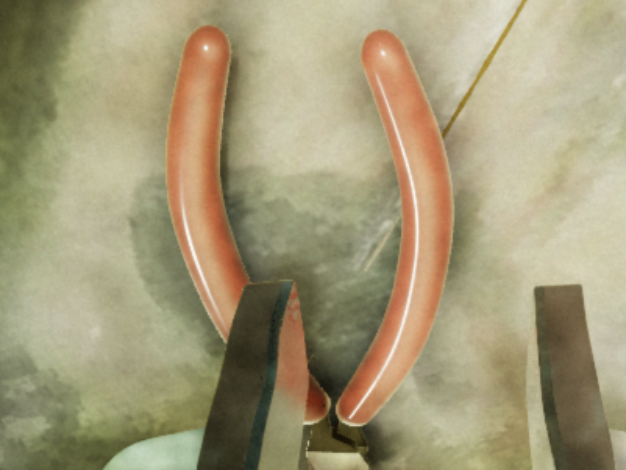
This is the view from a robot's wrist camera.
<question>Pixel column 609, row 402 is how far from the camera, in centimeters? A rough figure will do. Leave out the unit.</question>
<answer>20</answer>
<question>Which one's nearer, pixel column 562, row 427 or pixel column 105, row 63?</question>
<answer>pixel column 562, row 427</answer>
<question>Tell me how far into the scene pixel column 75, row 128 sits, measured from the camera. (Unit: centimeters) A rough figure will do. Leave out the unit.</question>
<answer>18</answer>
